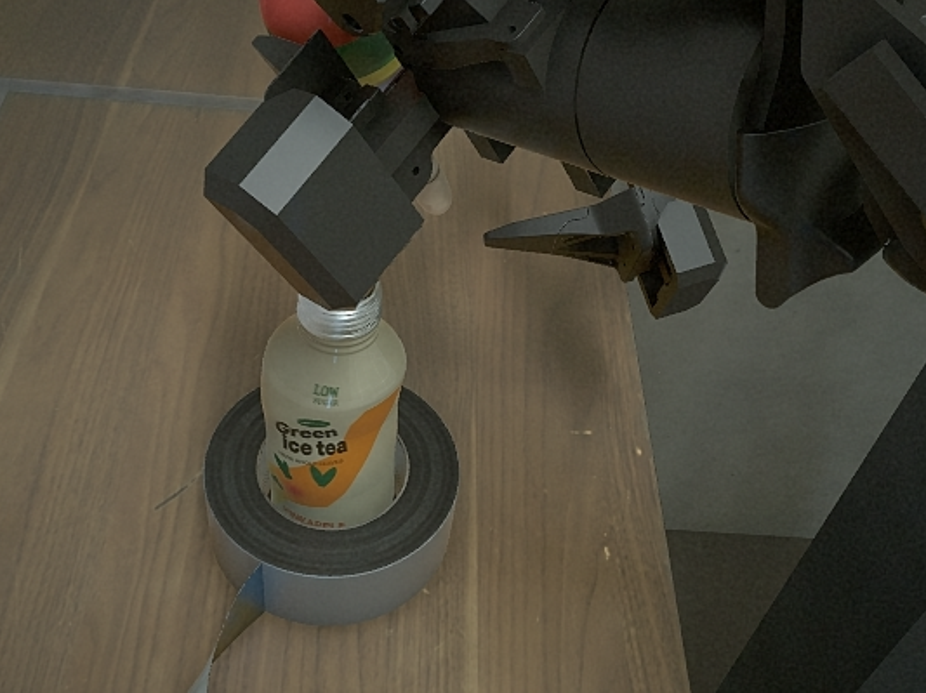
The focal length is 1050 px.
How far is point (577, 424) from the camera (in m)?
0.646
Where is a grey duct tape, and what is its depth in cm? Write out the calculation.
Location: (350, 587)
Edge pixels: (210, 533), (446, 549)
Apparent size = √((446 − 210)² + (549 − 533)²) = 237 px
Real size ≈ 12.0 cm
Depth = focal length × real size / apparent size = 1050 × 12.0 / 237 = 53.2 cm
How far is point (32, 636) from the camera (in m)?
0.517
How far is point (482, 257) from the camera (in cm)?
74.3
